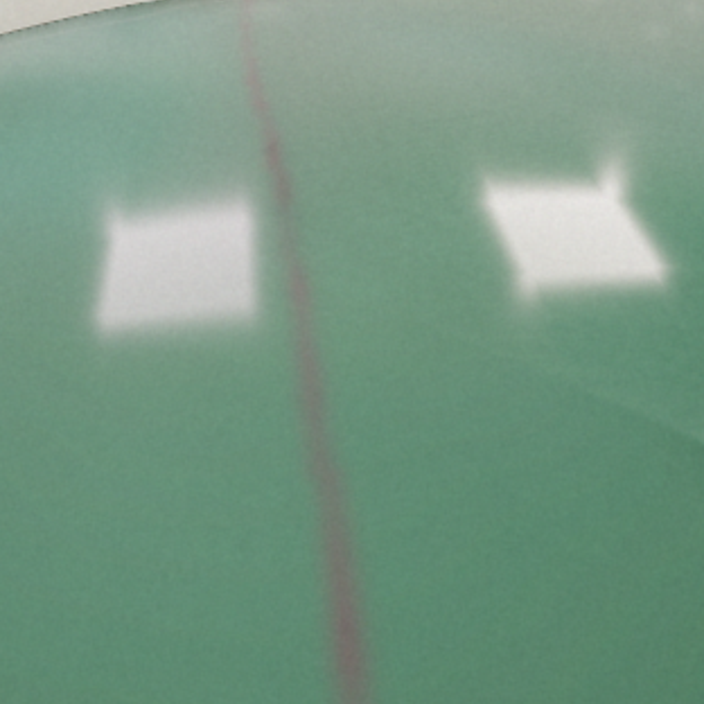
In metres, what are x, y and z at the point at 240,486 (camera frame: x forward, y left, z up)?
(0.272, 0.038, -0.045)

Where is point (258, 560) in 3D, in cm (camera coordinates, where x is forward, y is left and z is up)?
(24.9, 2.9, -6.5)

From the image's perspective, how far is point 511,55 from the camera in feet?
1.84

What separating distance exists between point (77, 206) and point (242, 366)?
0.550 ft

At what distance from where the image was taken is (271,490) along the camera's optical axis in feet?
0.89

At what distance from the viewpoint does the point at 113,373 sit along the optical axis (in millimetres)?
317

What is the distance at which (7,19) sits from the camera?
0.71 m

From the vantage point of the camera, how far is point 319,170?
0.43 meters

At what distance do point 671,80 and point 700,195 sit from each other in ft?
0.55

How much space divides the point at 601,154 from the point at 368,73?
0.563 ft

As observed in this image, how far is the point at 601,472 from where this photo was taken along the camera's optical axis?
10.78 inches

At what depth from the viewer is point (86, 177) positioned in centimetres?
44.3

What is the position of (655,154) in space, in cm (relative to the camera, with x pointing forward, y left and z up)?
(44.9, -17.5, 11.8)

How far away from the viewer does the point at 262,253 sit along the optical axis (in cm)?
37.5

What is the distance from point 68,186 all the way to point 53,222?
0.04 metres

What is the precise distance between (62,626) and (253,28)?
51.6 cm

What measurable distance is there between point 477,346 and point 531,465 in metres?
0.06

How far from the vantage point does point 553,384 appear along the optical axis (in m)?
0.31
